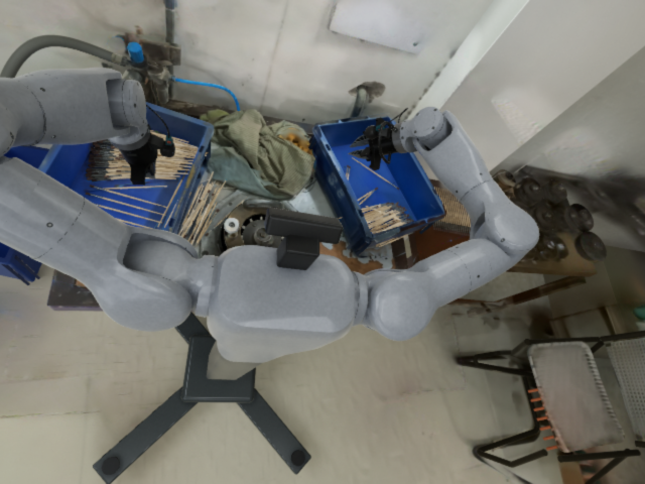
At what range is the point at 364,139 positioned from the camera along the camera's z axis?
1.040 meters

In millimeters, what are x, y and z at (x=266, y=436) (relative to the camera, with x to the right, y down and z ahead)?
(-223, 777, 1537)

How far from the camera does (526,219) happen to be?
734 mm

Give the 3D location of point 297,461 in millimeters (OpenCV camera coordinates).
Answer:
(-98, 874, 1528)

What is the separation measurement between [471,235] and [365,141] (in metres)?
0.402

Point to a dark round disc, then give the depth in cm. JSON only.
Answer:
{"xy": [596, 247], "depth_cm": 157.9}

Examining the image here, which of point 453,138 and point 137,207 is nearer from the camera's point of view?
point 453,138

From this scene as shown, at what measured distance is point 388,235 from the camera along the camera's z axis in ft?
3.591

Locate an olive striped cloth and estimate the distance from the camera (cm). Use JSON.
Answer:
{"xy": [280, 165], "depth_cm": 118.9}

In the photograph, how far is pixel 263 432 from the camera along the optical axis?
5.051 feet

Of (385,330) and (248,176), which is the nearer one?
(385,330)

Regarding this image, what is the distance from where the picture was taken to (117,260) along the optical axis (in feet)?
1.611

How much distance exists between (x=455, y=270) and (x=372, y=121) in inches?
29.81

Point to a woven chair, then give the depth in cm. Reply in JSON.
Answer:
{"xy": [578, 415], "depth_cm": 162.9}

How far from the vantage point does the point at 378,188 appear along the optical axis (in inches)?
51.67

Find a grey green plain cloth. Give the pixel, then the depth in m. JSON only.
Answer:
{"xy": [229, 157], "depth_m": 1.145}

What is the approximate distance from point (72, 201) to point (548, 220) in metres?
1.651

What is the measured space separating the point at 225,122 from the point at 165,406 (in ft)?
3.532

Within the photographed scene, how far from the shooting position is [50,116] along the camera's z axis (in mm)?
504

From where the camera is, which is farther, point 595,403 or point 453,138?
point 595,403

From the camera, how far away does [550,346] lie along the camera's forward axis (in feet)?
5.563

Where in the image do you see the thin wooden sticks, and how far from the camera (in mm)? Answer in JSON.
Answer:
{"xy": [203, 199], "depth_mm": 1091}

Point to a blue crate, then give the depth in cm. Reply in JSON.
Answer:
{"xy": [71, 161], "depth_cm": 96.7}
